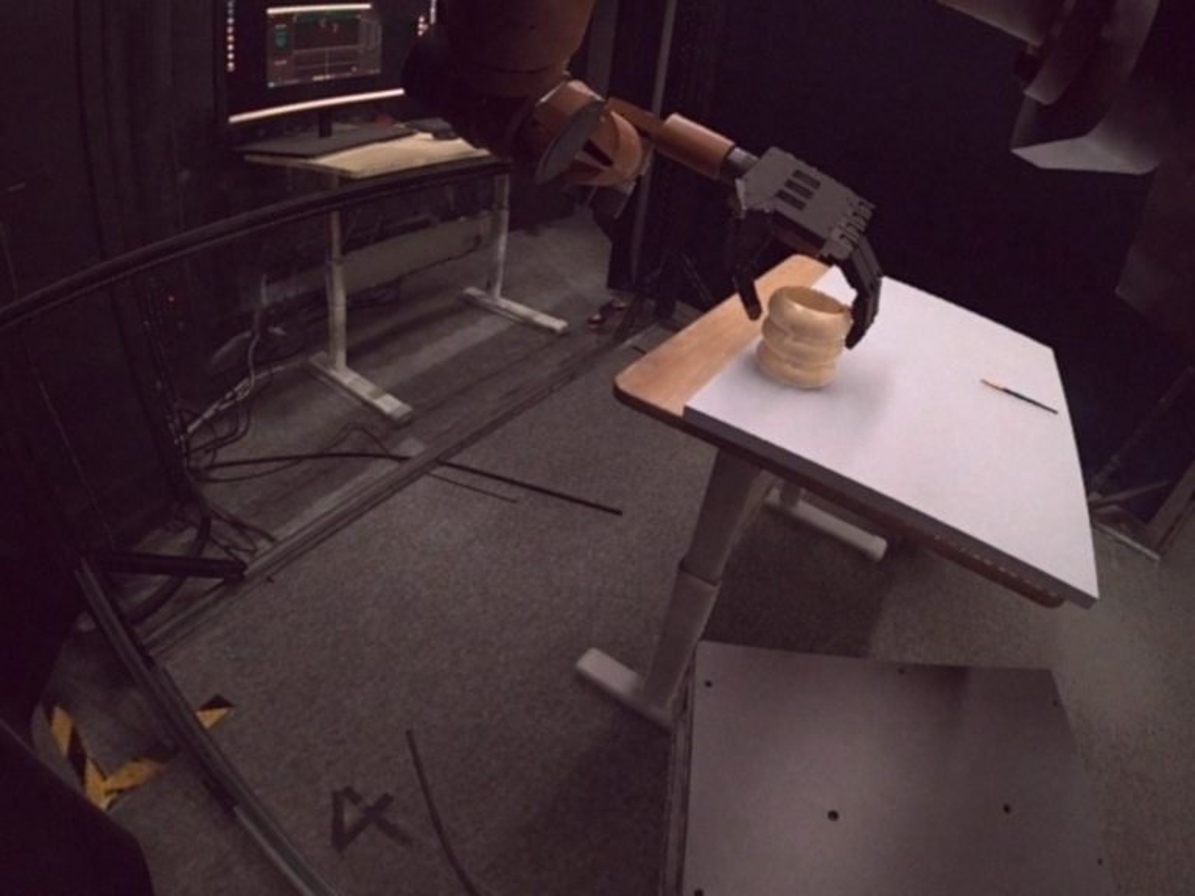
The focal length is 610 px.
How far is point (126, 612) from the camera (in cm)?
94.3
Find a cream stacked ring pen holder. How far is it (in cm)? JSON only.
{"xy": [811, 332], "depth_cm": 65.5}
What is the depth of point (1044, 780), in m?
0.52
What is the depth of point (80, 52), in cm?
61.7
